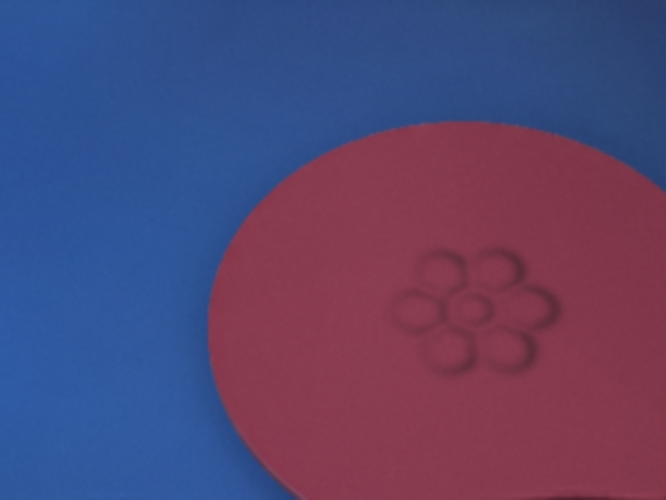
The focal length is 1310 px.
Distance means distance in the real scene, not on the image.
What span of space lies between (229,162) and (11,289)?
0.155ft

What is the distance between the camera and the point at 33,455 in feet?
0.686

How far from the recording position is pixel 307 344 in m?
0.217

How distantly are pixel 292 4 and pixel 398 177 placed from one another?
0.057 metres

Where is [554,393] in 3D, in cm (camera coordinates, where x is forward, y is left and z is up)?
(21.0, -3.5, -2.3)

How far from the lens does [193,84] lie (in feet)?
0.860

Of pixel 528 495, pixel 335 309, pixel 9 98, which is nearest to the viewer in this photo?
pixel 528 495

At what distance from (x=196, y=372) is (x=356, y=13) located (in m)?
0.094

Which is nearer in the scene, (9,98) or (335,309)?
(335,309)

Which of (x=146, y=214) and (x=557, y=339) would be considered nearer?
(x=557, y=339)

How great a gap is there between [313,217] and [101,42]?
6.8 cm

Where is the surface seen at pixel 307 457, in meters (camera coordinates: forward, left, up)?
(0.204, 0.004, -0.032)

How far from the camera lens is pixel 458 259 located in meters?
0.228

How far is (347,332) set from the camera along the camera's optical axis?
218 millimetres

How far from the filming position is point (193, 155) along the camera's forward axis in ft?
0.820

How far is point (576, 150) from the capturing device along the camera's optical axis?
0.243m

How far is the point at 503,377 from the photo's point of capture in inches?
8.35

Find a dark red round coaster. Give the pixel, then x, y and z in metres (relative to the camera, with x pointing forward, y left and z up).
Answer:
(524, 285), at (0.224, -0.033, -0.006)
